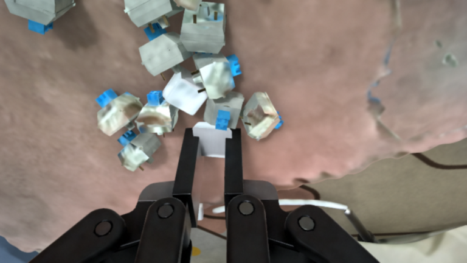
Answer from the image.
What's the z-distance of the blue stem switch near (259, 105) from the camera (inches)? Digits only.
4.5
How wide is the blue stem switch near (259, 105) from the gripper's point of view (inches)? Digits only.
0.6
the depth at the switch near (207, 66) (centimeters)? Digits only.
9.9
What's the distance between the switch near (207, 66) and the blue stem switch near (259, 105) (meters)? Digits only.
0.028
